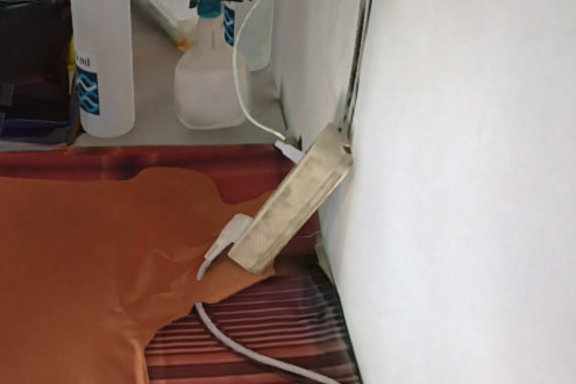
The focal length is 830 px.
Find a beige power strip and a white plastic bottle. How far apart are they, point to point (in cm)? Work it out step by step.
Beige power strip: pixel (325, 162), depth ≈ 79.2 cm
White plastic bottle: pixel (104, 37), depth ≈ 105.5 cm
Difference across the image ≈ 29.1 cm
Depth difference = 105.5 - 79.2 = 26.3 cm
Distance = √(difference across the image² + depth difference²) = √(29.1² + 26.3²) = 39.2 cm
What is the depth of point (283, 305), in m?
0.88
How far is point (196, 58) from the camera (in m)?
1.08
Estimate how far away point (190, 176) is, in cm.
105.3
